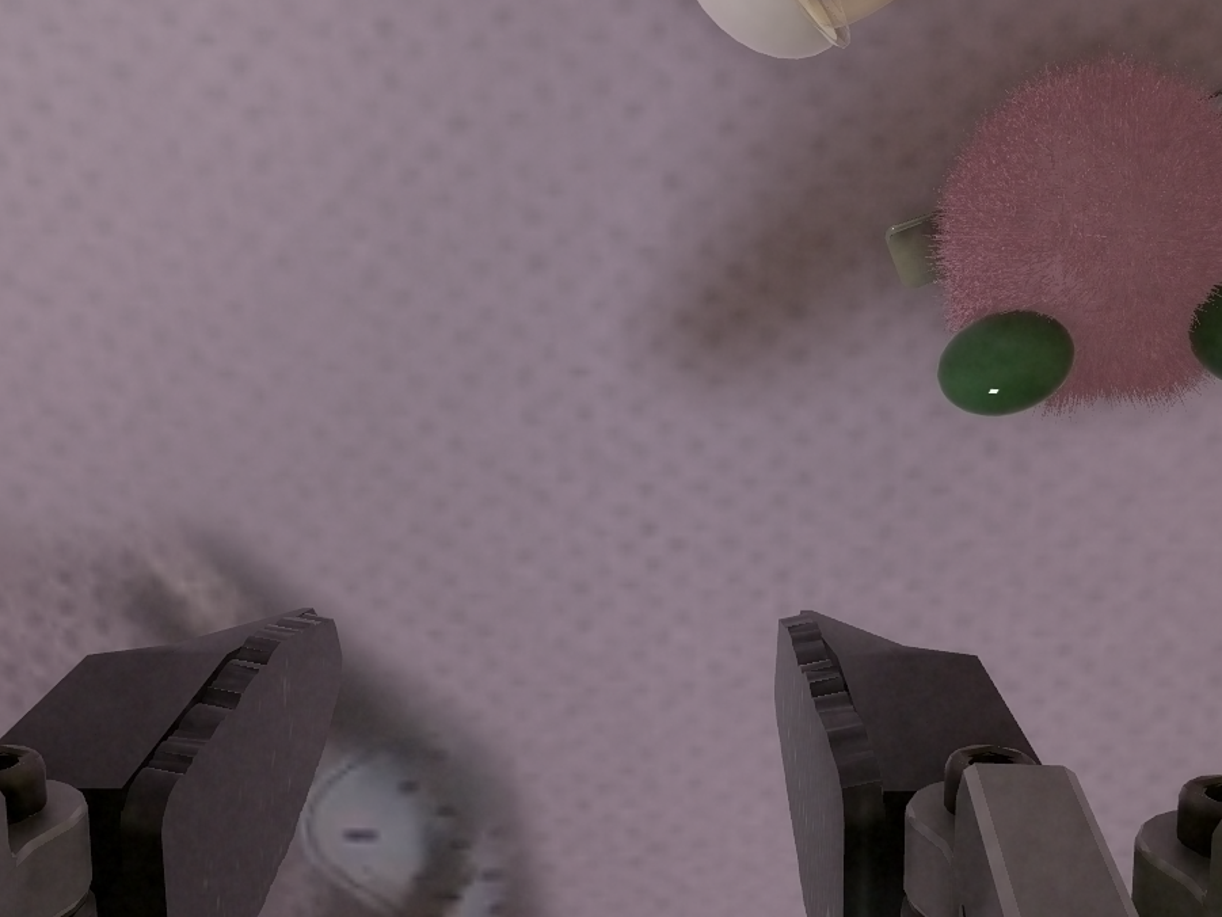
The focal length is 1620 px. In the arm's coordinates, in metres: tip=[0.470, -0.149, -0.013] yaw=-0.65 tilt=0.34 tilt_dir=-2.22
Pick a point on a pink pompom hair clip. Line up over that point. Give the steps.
Pink pompom hair clip: at (1118, 250)
Where the gripper would land: (579, 383)
Error right in the picture ≈ 0.057 m
Error up in the picture ≈ 0.032 m
Picture right, in the arm's axes = (cos(yaw), sin(yaw)) = (cos(-0.65), sin(-0.65)) = (0.796, -0.605)
Picture up, in the arm's axes = (-sin(yaw), cos(yaw)) = (0.605, 0.796)
Move = error right * picture right + error up * picture up = 0.057 * (0.796, -0.605) + 0.032 * (0.605, 0.796) = (0.065, -0.009) m
Target = tip + move = (0.470, -0.149) + (0.065, -0.009) = (0.535, -0.158) m
Distance to move = sqrt(0.065^2 + (-0.009)^2) = 0.066 m
Lined up before the move (within 0.02 m)? 0.066 >= 0.02, so no
